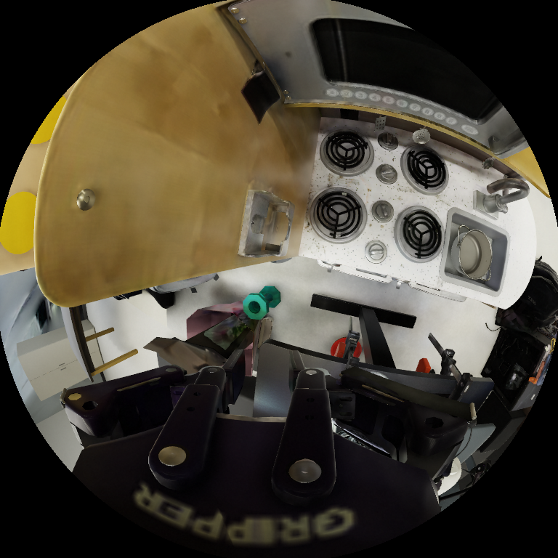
The horizontal offset in the image from the tool tip to the spot at <199, 245> is 0.052 m left.
Relative to the gripper, the spot at <341, 192> is on the right.
Measured along the approach axis, the fingertips are short of the spot at <339, 188> by 0.256 m.
Compared with the fingertips, the spot at <339, 188> sits off to the side by 0.146 m right.
